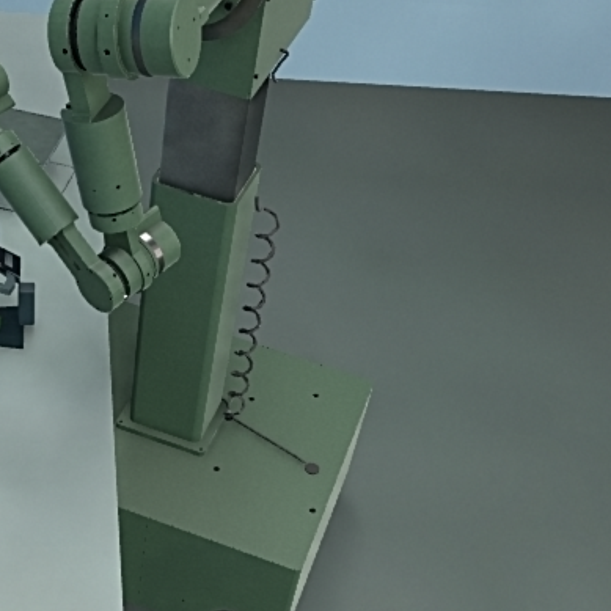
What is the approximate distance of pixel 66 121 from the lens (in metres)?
1.31

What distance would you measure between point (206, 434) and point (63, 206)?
0.80m

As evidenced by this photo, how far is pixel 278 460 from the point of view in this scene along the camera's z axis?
6.903ft

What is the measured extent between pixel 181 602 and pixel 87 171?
100.7 centimetres

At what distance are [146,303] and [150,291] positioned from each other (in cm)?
2.9

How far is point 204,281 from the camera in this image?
1859 mm

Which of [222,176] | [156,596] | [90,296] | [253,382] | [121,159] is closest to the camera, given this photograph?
[121,159]

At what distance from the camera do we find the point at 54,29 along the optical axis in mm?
1238

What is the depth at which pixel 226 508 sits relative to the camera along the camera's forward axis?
1989 mm

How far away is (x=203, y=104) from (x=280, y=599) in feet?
2.86

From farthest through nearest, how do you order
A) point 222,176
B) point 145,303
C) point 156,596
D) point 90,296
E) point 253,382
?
1. point 253,382
2. point 156,596
3. point 145,303
4. point 222,176
5. point 90,296

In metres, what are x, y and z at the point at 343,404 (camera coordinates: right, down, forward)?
(0.074, 0.199, 2.259)

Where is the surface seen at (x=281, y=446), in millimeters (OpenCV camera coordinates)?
(-45, 268, 2121)

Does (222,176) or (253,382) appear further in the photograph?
(253,382)

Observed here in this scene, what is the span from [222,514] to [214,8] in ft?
2.99

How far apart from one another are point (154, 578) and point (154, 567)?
32mm

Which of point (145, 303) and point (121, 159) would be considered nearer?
point (121, 159)

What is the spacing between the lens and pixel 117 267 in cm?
143.0

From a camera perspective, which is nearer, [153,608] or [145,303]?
[145,303]

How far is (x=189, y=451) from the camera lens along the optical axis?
2.08 metres

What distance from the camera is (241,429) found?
7.060 ft

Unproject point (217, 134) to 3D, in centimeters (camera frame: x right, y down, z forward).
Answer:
(-13.4, -25.5, 170.6)

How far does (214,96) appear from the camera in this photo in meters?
1.67
